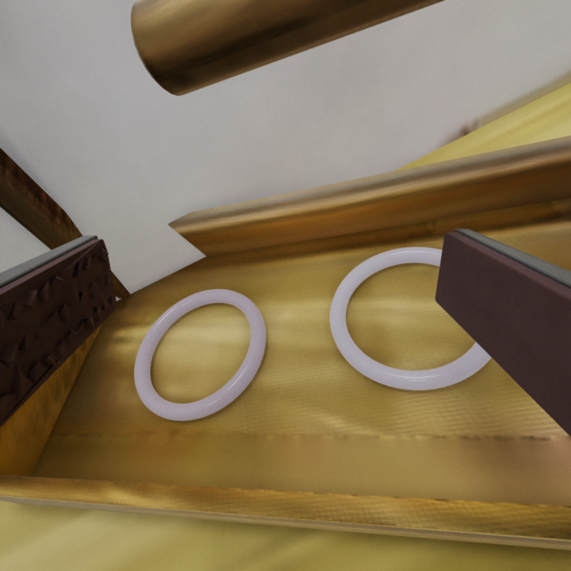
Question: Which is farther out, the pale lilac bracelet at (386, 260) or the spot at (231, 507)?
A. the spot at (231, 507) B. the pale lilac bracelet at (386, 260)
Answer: B

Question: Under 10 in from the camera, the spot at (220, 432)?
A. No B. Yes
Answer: B

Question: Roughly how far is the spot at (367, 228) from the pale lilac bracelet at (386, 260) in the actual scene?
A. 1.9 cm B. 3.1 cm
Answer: B

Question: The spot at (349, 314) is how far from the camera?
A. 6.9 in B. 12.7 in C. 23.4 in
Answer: A

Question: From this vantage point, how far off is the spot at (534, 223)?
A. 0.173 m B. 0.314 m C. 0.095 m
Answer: A

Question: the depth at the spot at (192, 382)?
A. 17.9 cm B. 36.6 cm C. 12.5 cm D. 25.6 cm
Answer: A

